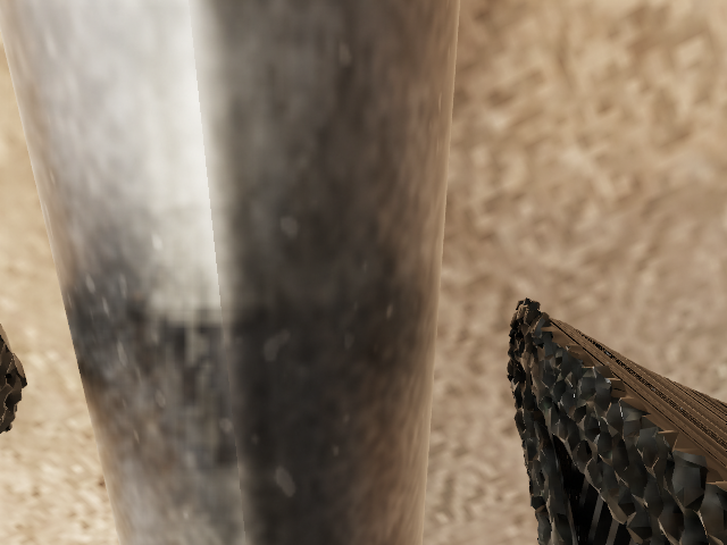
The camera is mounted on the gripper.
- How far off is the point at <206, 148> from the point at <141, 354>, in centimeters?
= 3.0
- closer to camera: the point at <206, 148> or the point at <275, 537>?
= point at <206, 148>
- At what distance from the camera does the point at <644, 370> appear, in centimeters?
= 8.5
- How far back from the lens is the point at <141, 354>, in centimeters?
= 8.8
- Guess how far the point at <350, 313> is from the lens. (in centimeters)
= 8.8
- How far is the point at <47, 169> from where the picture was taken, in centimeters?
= 8.3
